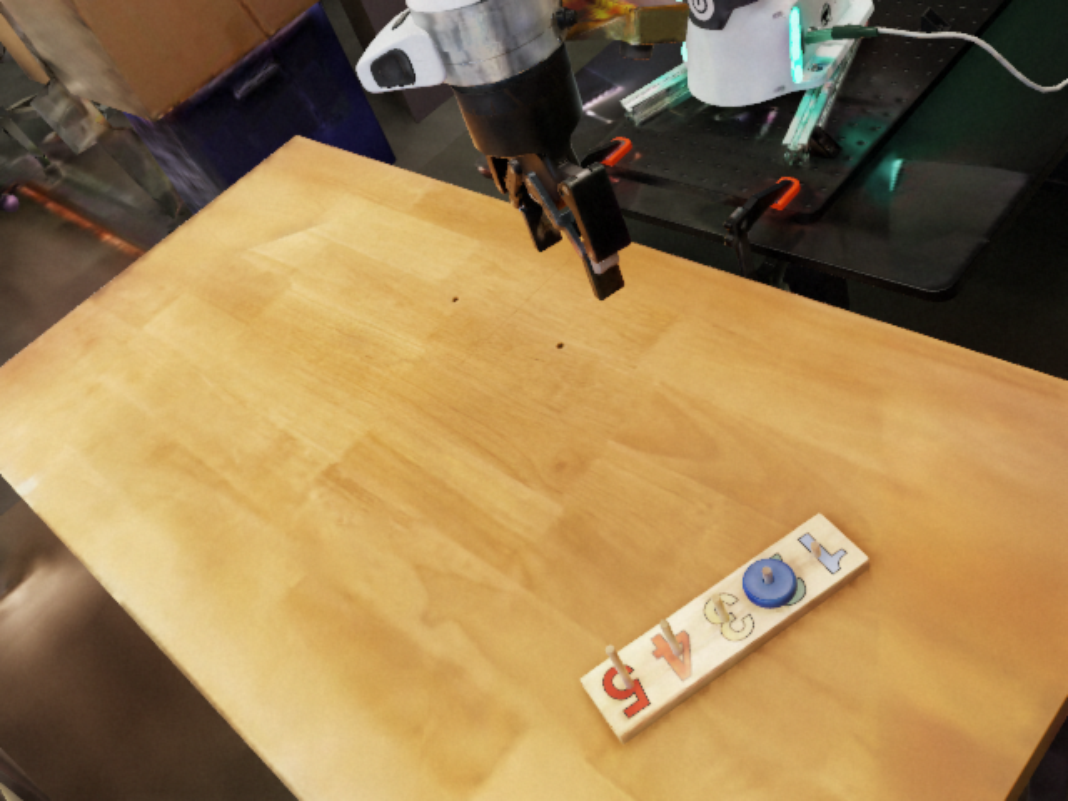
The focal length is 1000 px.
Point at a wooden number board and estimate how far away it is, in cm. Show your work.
Position in the image: (661, 685)
Endpoints: (597, 708), (843, 534)
Apparent span = √((843 − 597)² + (708 − 534)²) = 301 px
True span ≈ 21.7 cm
Depth = focal length × true span / apparent span = 1000 × 21.7 / 301 = 72.1 cm
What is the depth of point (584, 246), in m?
0.639
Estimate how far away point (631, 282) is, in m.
1.004
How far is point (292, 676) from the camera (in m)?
0.807
